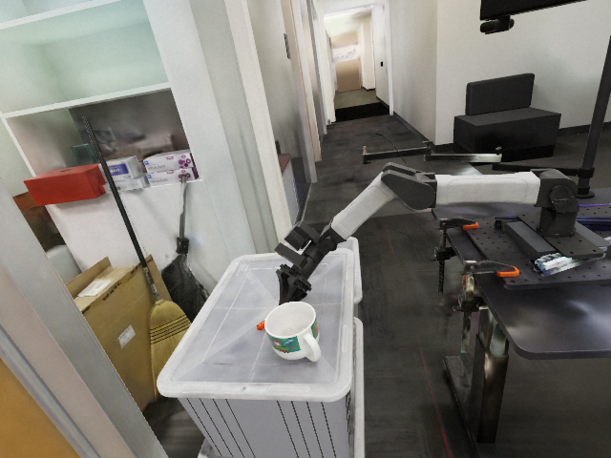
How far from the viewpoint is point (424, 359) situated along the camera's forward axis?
139.1 centimetres

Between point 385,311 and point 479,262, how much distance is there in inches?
43.55

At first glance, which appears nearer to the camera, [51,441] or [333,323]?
[51,441]

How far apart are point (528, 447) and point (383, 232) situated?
1.603m

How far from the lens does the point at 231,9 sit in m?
1.460

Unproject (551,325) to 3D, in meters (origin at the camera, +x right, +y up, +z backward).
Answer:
(0.414, -0.163, -0.536)

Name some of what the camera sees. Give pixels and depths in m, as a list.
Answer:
- white cup (282, 329): 0.786 m

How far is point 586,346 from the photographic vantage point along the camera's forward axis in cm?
49.0

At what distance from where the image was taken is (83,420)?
0.525 meters

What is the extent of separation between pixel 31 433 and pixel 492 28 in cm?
75.8

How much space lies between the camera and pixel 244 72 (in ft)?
5.163

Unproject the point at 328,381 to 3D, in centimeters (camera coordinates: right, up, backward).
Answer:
(4.9, -31.7, -66.2)

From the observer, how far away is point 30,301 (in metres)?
0.415

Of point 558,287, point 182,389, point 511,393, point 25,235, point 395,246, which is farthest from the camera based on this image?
point 395,246

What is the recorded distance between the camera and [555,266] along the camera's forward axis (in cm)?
62.1

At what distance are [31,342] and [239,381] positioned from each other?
390mm

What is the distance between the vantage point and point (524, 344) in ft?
1.676

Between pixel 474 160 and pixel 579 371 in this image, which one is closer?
pixel 474 160
